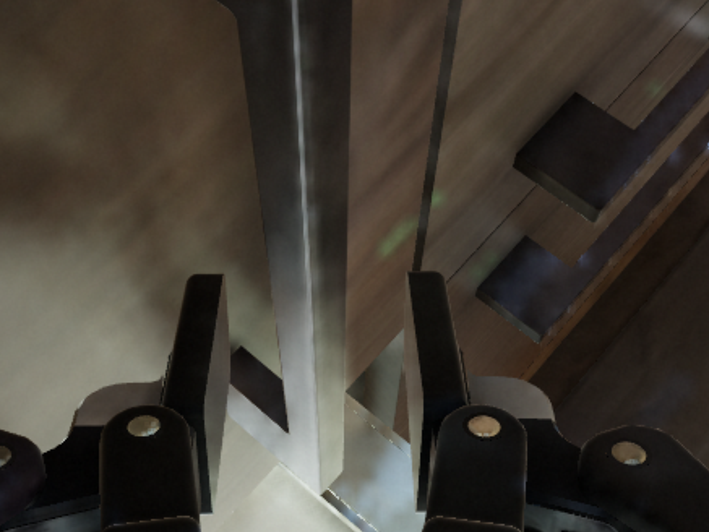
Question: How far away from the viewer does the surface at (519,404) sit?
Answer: 0.154 m

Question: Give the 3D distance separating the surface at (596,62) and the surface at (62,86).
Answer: 0.265 m

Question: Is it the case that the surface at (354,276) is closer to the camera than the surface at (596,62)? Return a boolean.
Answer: True

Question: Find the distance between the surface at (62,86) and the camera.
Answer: 0.142 m

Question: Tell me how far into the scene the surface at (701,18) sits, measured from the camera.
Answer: 0.480 m

